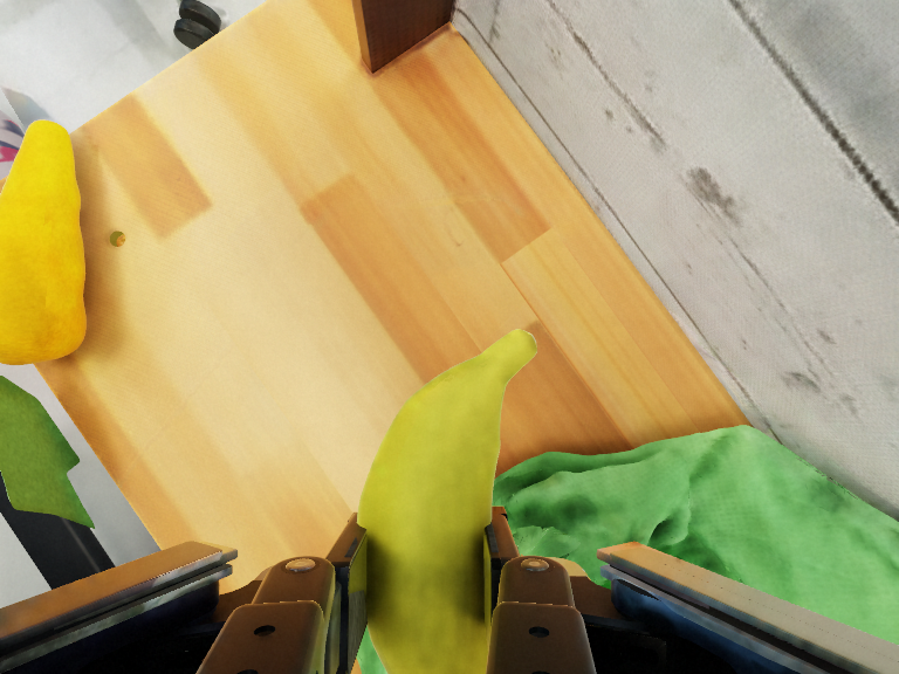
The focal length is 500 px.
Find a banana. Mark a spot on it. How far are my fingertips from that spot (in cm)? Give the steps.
Where the fingertips would meet: pixel (427, 551), depth ≈ 13.3 cm
Banana: pixel (434, 493), depth ≈ 11.0 cm
Ahead = object depth − fingertip depth = 11.0 − 13.3 = -2.3 cm
Right of the fingertips ≈ 0.3 cm
Down from the fingertips ≈ -2.2 cm
Total distance = √(ahead² + right² + down²) = √((-2.3)² + 0.3² + (-2.2)²) = 3.2 cm
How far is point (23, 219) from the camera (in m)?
0.197
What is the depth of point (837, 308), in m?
0.144
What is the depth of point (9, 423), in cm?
19.8
